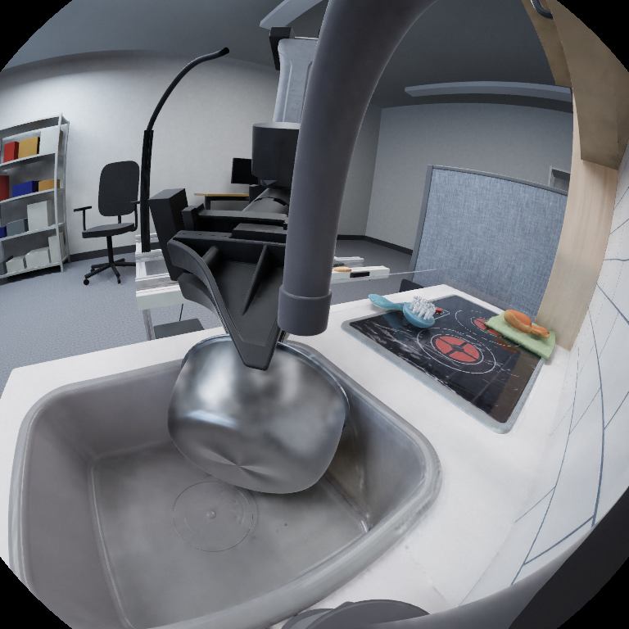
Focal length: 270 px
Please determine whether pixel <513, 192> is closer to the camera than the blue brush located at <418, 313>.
No

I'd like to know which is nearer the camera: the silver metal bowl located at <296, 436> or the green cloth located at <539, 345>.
silver metal bowl

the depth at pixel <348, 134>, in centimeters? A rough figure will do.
7

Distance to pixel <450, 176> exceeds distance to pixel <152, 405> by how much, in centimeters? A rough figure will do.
33

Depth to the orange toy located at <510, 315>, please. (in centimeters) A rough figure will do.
31

